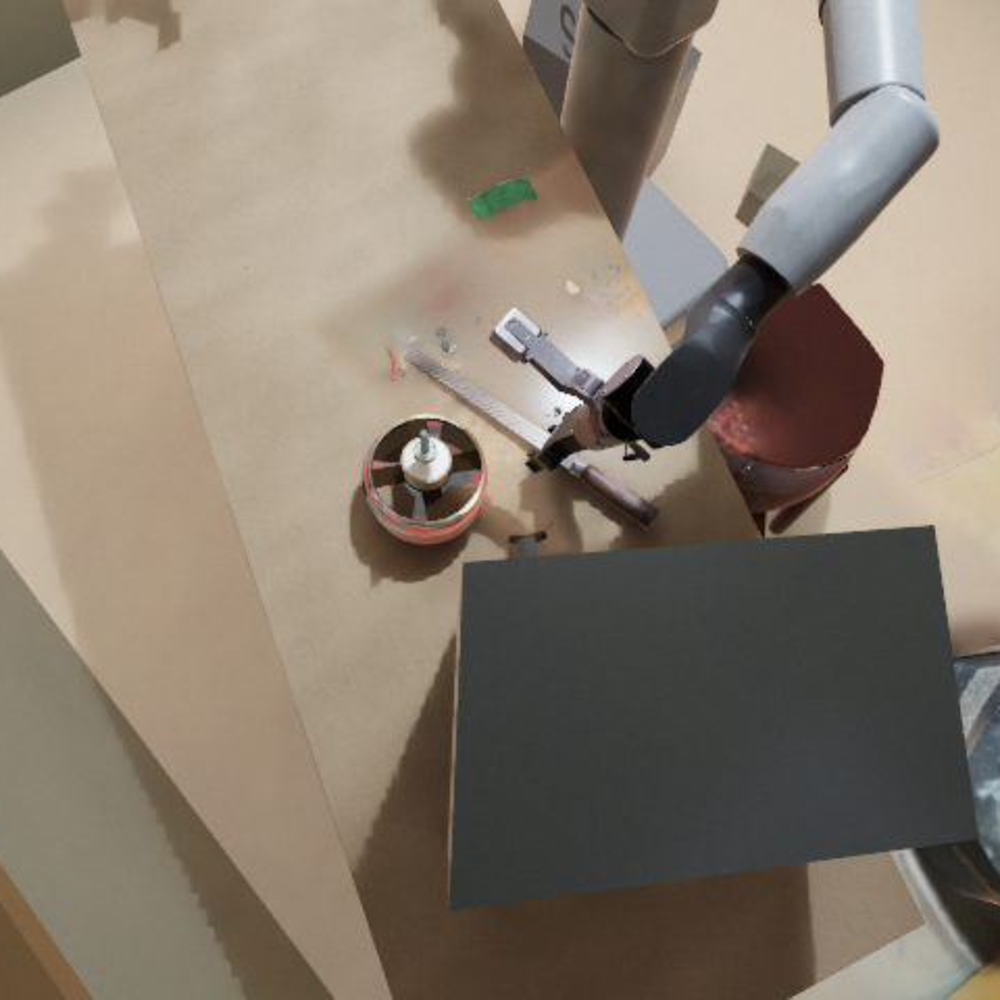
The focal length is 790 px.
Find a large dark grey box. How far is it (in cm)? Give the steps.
Location: (615, 765)
Edge pixels: (452, 737), (953, 669)
Size in the image = sqrt((953 - 452)**2 + (737 - 669)**2) = 506 px
True size ~ 41.0 cm
Depth = focal length * true size / size in the image = 790 * 41.0 / 506 = 64.0 cm
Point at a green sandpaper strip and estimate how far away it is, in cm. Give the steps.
Location: (480, 209)
Edge pixels: (471, 208), (531, 186)
Size in the image = sqrt((531 - 471)**2 + (208 - 186)**2) = 64 px
True size ~ 9.5 cm
Depth = focal length * true size / size in the image = 790 * 9.5 / 64 = 117.3 cm
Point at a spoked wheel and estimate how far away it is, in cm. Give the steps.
Location: (423, 465)
Edge pixels: (426, 415), (426, 528)
Size in the image = 528 - 415 = 113 px
True size ~ 13.9 cm
Depth = focal length * true size / size in the image = 790 * 13.9 / 113 = 97.2 cm
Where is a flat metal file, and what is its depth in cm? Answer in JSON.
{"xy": [501, 415], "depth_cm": 102.6}
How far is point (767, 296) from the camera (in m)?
0.744
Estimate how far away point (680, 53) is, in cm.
112.5
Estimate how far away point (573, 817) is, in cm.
58.4
